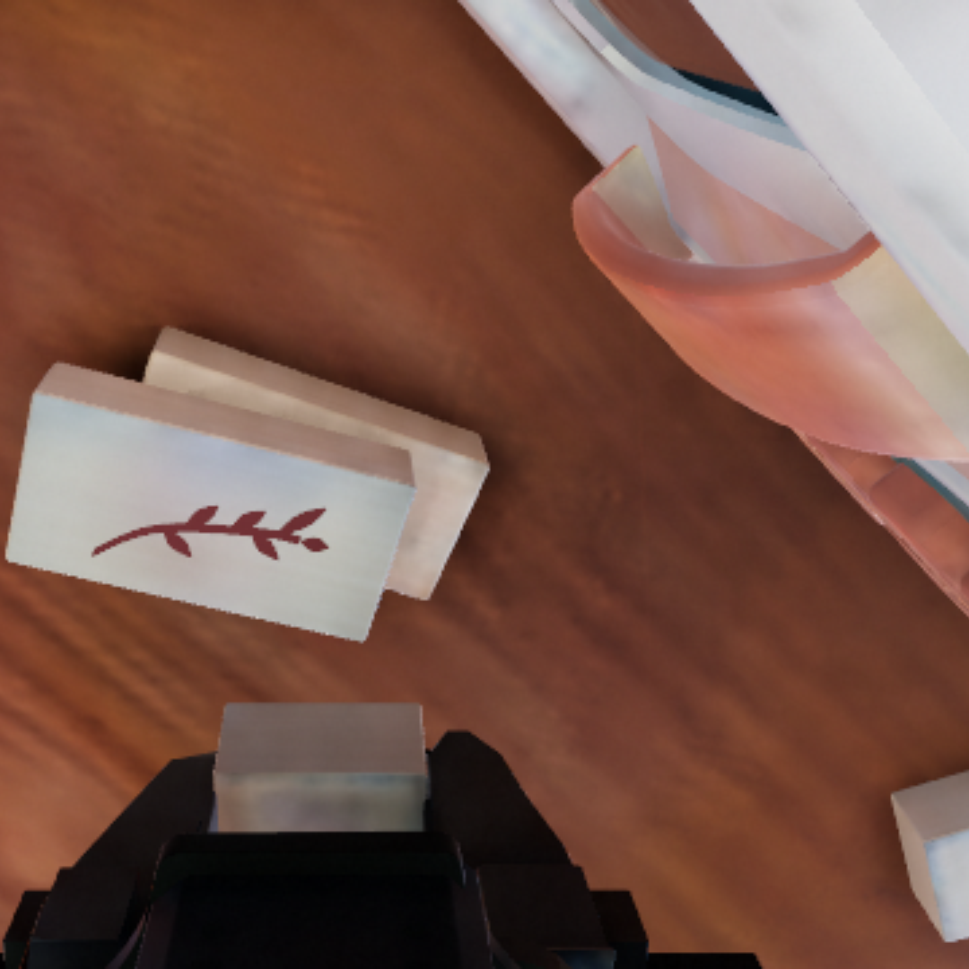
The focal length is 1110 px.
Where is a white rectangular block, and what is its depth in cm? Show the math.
Pixel: (200, 499)
Endpoints: (21, 458), (395, 551)
Span in pixels = √((395 − 21)² + (551 − 458)²) = 385 px
Real span ≈ 6.1 cm
Distance = focal length × real span / span in pixels = 1110 × 6.1 / 385 = 17.6 cm
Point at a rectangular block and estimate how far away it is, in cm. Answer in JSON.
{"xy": [448, 461], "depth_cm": 19.1}
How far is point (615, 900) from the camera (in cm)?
12.9
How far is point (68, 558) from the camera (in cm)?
18.1
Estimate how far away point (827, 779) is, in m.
0.240
